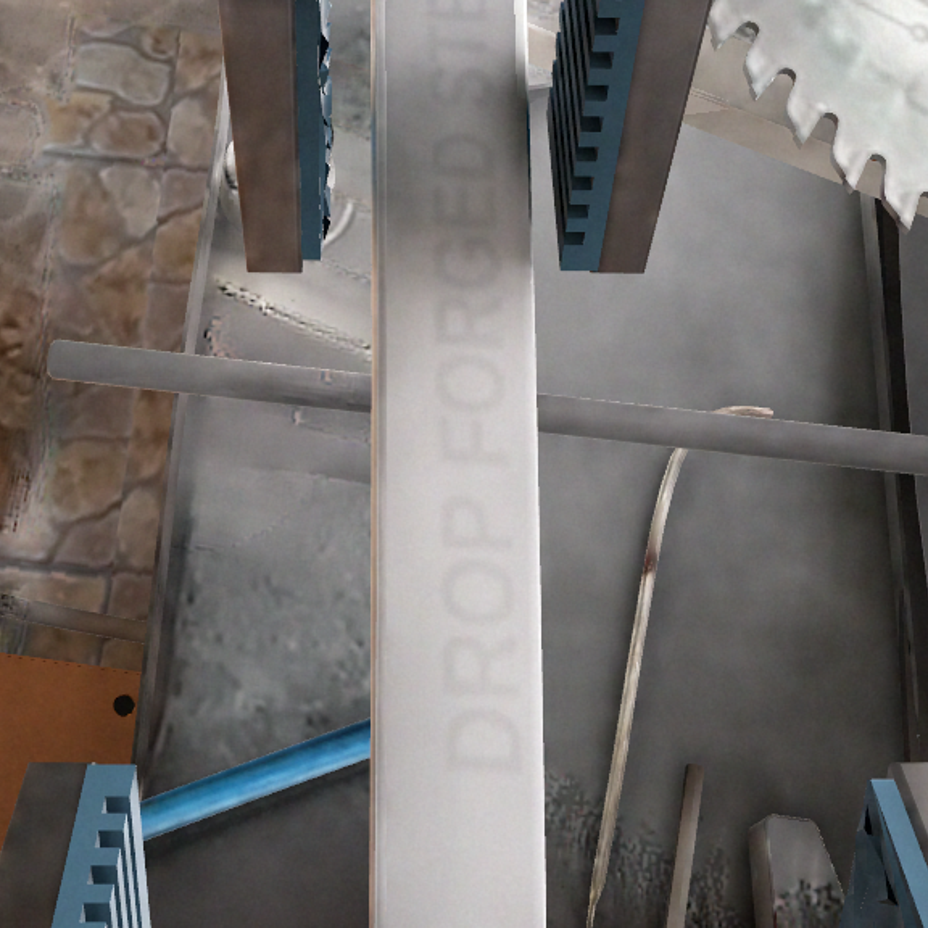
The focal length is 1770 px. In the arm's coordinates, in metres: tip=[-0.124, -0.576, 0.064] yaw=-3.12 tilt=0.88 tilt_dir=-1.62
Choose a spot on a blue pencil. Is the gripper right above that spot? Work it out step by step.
Blue pencil: pixel (347, 745)
Spot straight below the gripper: (461, 899)
Error right in the image ≈ 0.009 m, after correcting for the viewing angle (in raw pixels, the point is left of the landing spot)
Error up in the image ≈ 0.081 m
Image right, in the arm's axes = (cos(yaw), sin(yaw)) = (cos(-3.12), sin(-3.12)) = (-1.000, -0.022)
Image up, in the arm's axes = (-sin(yaw), cos(yaw)) = (0.022, -1.000)
Move = error right · image right + error up · image up = 0.009 · (-1.000, -0.022) + 0.081 · (0.022, -1.000) = (-0.007, -0.081) m
Goal = tip + move = (-0.124, -0.576) + (-0.007, -0.081) = (-0.131, -0.657) m
Length of the move = √((-0.007)² + (-0.081)²) = 0.081 m
Lined up (within 0.02 m)? 0.081 ≥ 0.02, so no
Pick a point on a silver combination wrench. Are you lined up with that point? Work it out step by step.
Silver combination wrench: pixel (451, 543)
Spot straight below the gripper: (461, 899)
Error right in the image ≈ 0.000 m
Error up in the image ≈ 0.035 m
Image right, in the arm's axes = (cos(yaw), sin(yaw)) = (cos(-3.12), sin(-3.12)) = (-1.000, -0.022)
Image up, in the arm's axes = (-sin(yaw), cos(yaw)) = (0.022, -1.000)
Move = error right · image right + error up · image up = 0.000 · (-1.000, -0.022) + 0.035 · (0.022, -1.000) = (0.001, -0.035) m
Goal = tip + move = (-0.124, -0.576) + (0.001, -0.035) = (-0.123, -0.611) m
Length of the move = √(0.001² + (-0.035)²) = 0.035 m
Lined up (within 0.02 m)? 0.035 ≥ 0.02, so no
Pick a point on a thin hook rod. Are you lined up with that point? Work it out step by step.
Thin hook rod: pixel (622, 749)
Spot straight below the gripper: (461, 899)
Error right in the image ≈ 0.093 m
Error up in the image ≈ 0.083 m
Image right, in the arm's axes = (cos(yaw), sin(yaw)) = (cos(-3.12), sin(-3.12)) = (-1.000, -0.022)
Image up, in the arm's axes = (-sin(yaw), cos(yaw)) = (0.022, -1.000)
Move = error right · image right + error up · image up = 0.093 · (-1.000, -0.022) + 0.083 · (0.022, -1.000) = (-0.091, -0.085) m
Goal = tip + move = (-0.124, -0.576) + (-0.091, -0.085) = (-0.215, -0.661) m
Length of the move = √((-0.091)² + (-0.085)²) = 0.125 m
Lined up (within 0.02 m)? 0.125 ≥ 0.02, so no
